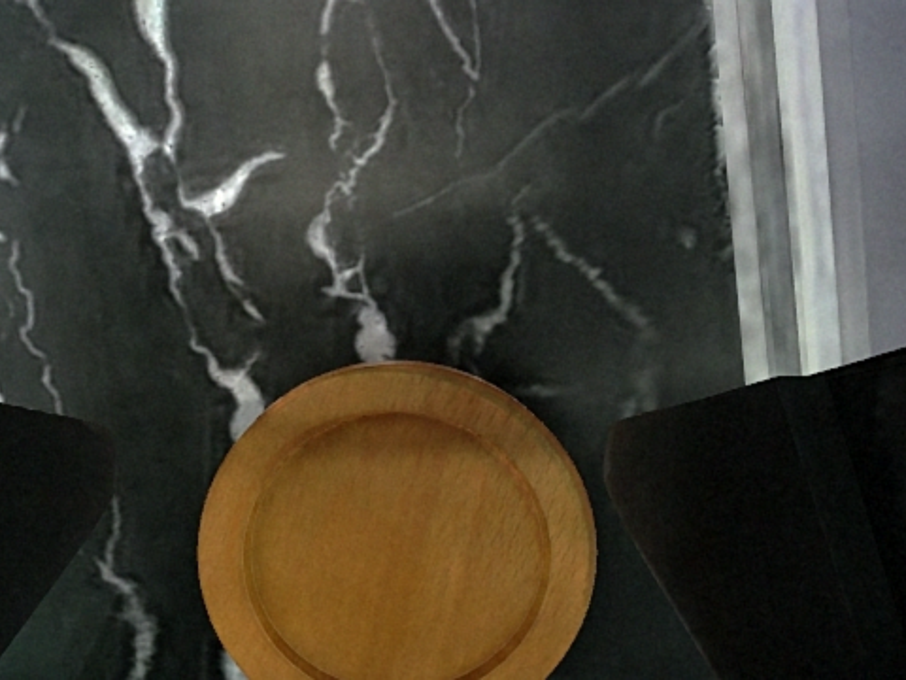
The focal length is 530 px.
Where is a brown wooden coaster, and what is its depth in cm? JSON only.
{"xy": [342, 490], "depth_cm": 12.1}
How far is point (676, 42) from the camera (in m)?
0.114
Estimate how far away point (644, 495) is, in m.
0.085
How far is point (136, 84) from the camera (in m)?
0.115
